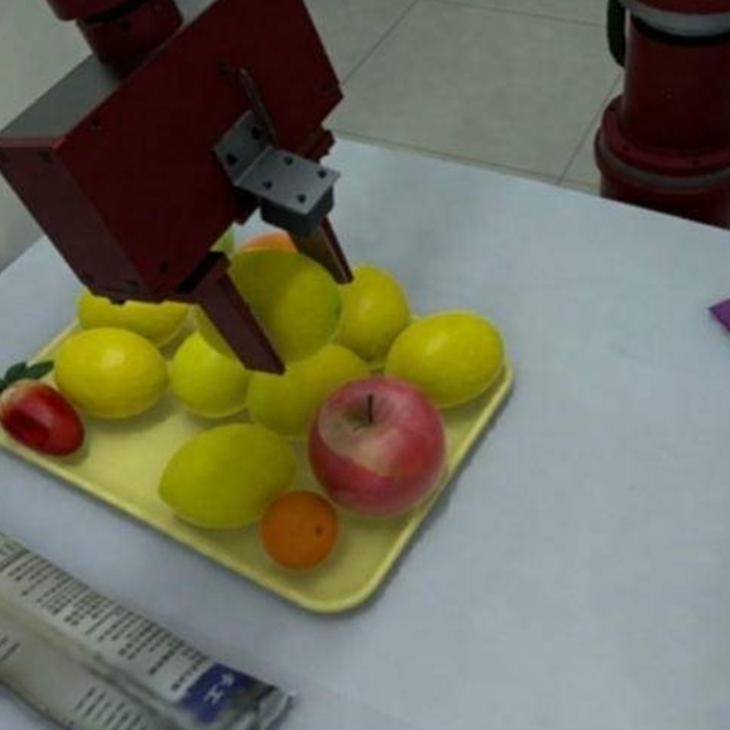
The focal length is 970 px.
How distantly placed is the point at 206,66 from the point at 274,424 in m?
0.268

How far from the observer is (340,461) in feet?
1.775

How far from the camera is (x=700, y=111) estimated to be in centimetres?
78.9

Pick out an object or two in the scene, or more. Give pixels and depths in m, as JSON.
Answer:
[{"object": "yellow lemon", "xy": [108, 379], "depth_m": 0.622}, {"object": "red apple", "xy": [386, 461], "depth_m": 0.536}, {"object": "red strawberry", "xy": [35, 406], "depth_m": 0.627}, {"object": "small orange fruit", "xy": [310, 530], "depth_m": 0.539}]

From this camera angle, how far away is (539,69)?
87.72 inches

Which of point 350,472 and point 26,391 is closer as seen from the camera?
point 350,472

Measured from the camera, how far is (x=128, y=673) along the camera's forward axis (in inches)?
20.16

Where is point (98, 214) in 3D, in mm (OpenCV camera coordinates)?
(-94, -54, 348)

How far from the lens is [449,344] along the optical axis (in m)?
0.596

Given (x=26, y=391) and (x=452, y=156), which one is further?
(x=452, y=156)

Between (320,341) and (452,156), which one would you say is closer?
(320,341)

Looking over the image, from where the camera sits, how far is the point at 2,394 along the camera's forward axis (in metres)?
0.640

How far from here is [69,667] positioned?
0.519 m

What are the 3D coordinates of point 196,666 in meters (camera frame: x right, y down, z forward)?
(-0.088, 0.156, 0.515)

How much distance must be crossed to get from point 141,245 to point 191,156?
4.2 centimetres

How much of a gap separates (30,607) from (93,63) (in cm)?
31.0

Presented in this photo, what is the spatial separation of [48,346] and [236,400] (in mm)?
166

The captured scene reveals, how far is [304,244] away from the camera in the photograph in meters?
0.474
